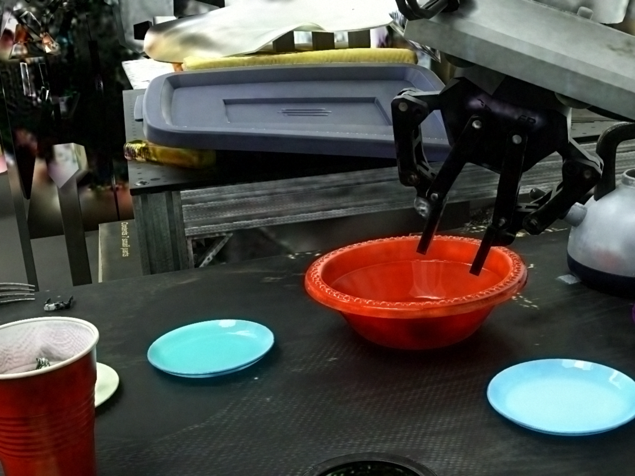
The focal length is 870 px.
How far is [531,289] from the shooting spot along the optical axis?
2.549ft

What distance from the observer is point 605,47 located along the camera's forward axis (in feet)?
1.393

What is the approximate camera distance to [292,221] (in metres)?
0.948

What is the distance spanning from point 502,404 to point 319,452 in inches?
5.02

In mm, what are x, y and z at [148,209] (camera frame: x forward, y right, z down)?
(918, -179, -30)

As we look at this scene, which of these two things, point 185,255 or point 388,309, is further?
point 185,255

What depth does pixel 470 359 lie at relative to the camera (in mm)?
653

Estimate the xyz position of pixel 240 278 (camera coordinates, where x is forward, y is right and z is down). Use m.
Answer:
(0.853, -0.075, 0.040)

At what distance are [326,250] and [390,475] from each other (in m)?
0.408

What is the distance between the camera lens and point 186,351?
0.692 meters

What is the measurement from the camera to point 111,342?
728 millimetres

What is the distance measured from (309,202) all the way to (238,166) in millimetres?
89

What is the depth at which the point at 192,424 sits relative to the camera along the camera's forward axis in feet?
1.934

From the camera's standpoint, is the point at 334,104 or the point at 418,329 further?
the point at 334,104

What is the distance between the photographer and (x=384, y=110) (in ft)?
3.367

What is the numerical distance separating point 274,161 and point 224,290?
0.202 meters

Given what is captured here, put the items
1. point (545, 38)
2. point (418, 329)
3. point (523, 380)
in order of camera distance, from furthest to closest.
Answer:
point (418, 329) > point (523, 380) > point (545, 38)
